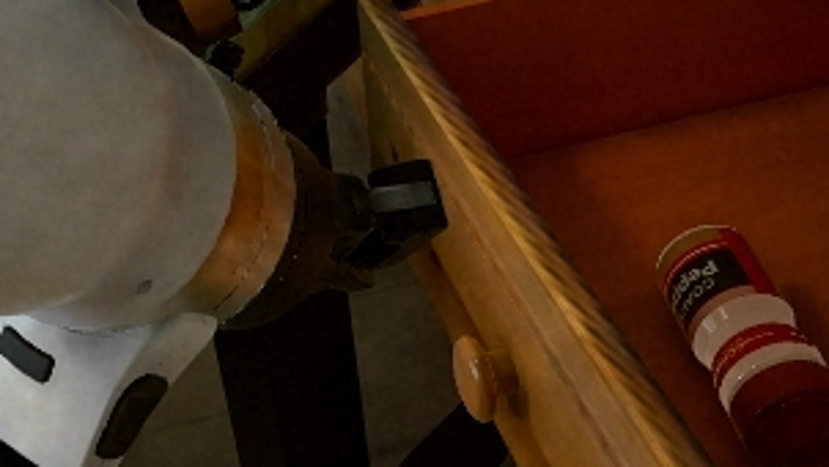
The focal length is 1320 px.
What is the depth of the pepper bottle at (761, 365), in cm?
68.8
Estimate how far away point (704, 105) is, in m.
0.881
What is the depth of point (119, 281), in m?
0.337
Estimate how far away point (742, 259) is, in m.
0.686
